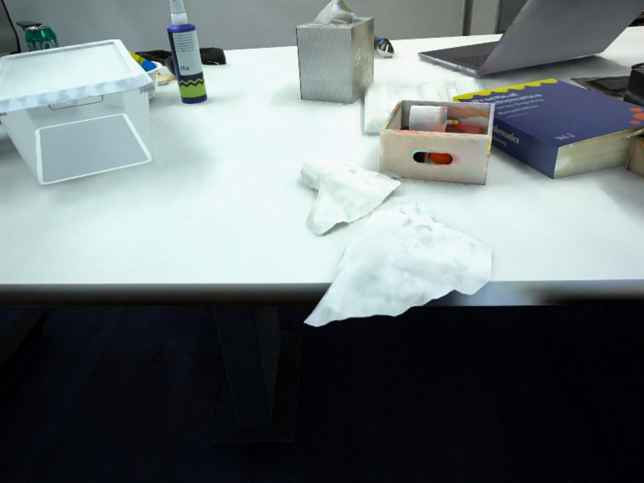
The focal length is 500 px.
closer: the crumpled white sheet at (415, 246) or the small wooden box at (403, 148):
crumpled white sheet
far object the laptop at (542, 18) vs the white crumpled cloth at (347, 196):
laptop
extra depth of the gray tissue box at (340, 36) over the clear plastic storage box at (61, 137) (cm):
21.5
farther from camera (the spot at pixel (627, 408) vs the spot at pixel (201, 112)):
spot at pixel (627, 408)
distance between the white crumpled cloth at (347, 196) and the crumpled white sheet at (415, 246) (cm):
13.1
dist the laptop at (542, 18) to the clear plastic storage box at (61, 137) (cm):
84.0
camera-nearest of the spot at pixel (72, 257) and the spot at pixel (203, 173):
spot at pixel (72, 257)
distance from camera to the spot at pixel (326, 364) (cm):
138.3
